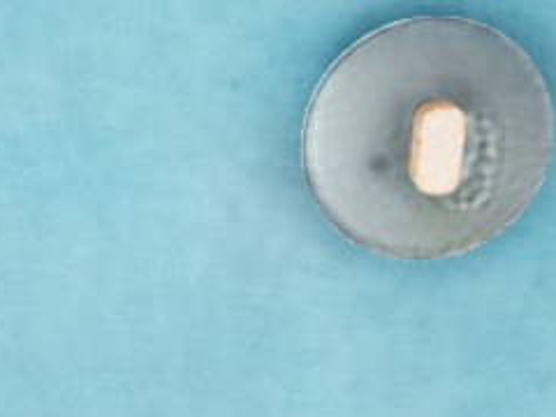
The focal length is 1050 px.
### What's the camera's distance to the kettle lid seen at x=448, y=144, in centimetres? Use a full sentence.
From the viewpoint of this photo, the kettle lid seen at x=448, y=144 is 25.8 cm away.

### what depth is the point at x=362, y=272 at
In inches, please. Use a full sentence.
The camera sees the point at x=362, y=272 at a depth of 11.6 in.

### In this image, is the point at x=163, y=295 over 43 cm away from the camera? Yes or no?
No.

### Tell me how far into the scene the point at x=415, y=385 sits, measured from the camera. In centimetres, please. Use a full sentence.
The point at x=415, y=385 lies at roughly 30.7 cm from the camera.

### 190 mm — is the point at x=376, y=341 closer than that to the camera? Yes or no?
No.

